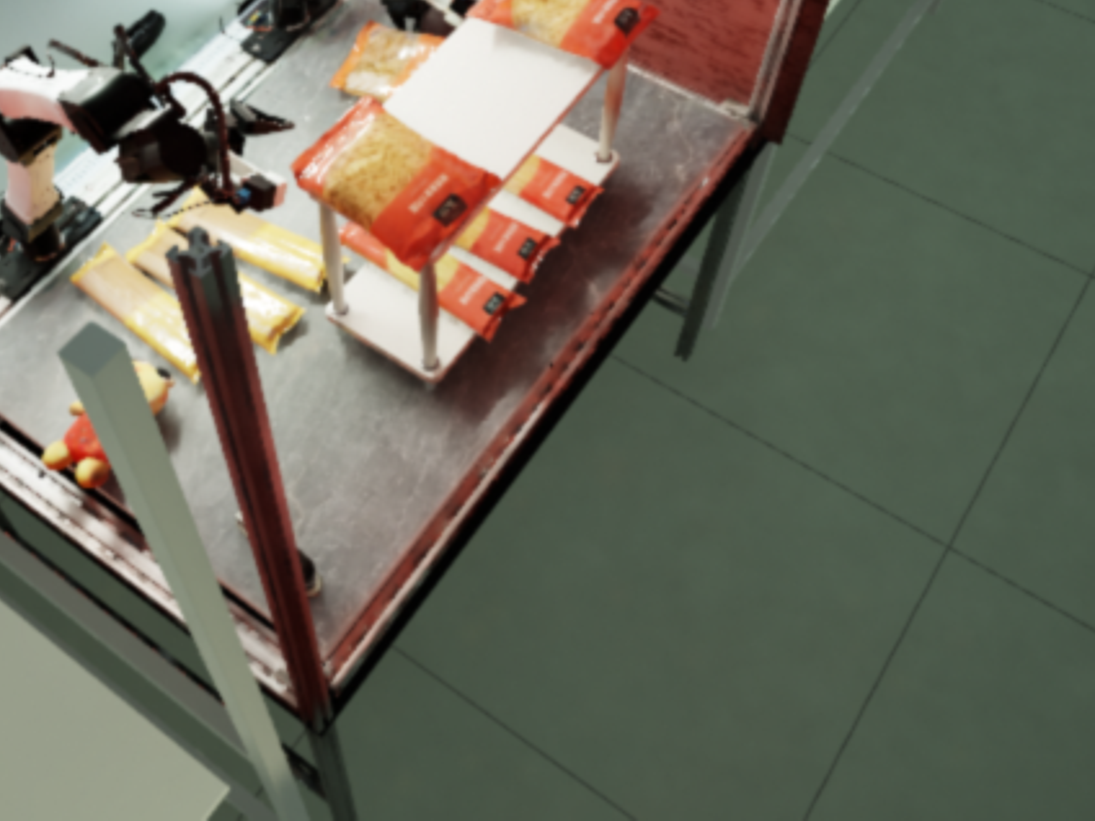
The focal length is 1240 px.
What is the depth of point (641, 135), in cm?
203.5
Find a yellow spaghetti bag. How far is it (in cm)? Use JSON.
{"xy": [130, 300], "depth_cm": 185.6}
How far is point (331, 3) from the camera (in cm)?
221.7
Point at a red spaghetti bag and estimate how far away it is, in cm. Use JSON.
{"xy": [473, 295], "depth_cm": 175.8}
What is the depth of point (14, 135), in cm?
155.6
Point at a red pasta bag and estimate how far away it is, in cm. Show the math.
Location: (399, 192)
Opposite edges: (357, 224), (423, 136)
Apparent span = √((423 − 357)² + (224 − 136)²) = 110 px
True span ≈ 14.1 cm
Depth = focal length × true span / apparent span = 1240 × 14.1 / 110 = 158.9 cm
